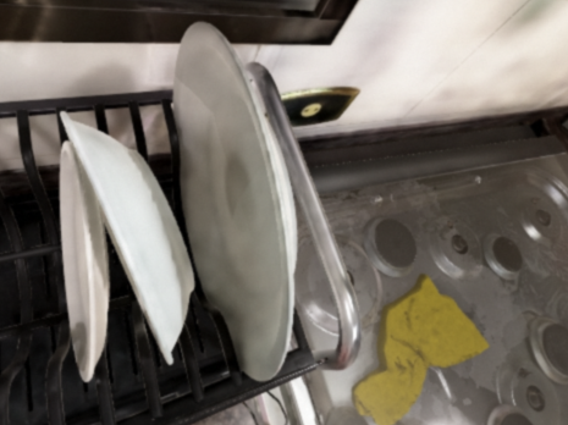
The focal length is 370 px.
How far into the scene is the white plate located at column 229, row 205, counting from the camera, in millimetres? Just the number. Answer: 306
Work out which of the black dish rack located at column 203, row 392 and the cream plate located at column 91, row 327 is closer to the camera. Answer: cream plate
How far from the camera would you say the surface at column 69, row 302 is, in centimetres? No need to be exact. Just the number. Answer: 32
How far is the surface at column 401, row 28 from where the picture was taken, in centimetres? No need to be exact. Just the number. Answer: 40
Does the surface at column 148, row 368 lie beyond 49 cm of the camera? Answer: nope
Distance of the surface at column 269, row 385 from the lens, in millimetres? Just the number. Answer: 274
